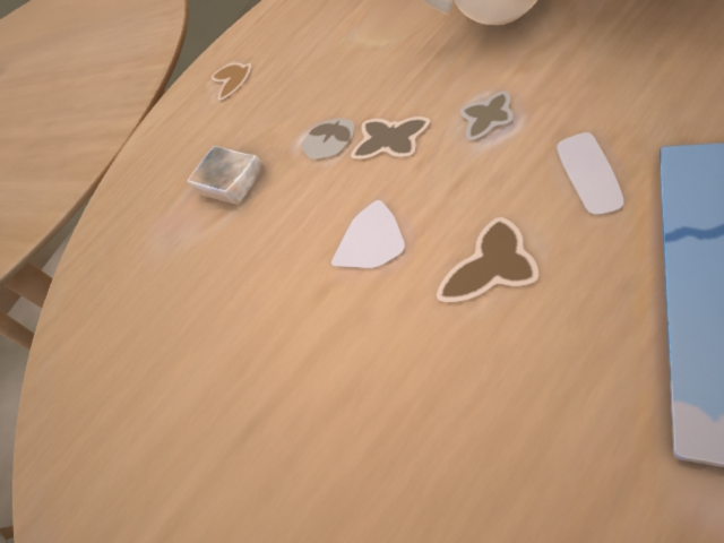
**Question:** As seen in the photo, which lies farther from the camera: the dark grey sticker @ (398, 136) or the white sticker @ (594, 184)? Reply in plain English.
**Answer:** Given the dark grey sticker @ (398, 136) and the white sticker @ (594, 184), the farther one from the lens is the dark grey sticker.

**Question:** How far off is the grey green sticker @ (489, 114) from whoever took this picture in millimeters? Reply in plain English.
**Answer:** The grey green sticker @ (489, 114) is at a depth of 427 millimetres.

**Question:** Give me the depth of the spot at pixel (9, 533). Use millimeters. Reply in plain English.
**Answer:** The camera is separated from the spot at pixel (9, 533) by 1153 millimetres.

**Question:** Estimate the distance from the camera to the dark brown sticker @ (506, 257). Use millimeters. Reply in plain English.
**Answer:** The distance between the lens and the dark brown sticker @ (506, 257) is 354 millimetres.

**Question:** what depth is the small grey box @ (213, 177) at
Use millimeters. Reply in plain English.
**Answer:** From the viewpoint of this photo, the small grey box @ (213, 177) is 504 millimetres away.

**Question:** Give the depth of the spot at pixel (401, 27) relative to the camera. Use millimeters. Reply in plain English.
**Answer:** Looking through the camera, the spot at pixel (401, 27) is about 542 millimetres away.

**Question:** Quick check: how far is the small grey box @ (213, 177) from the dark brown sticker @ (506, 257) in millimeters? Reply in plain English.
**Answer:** The segment joining the small grey box @ (213, 177) and the dark brown sticker @ (506, 257) has a length of 300 millimetres.

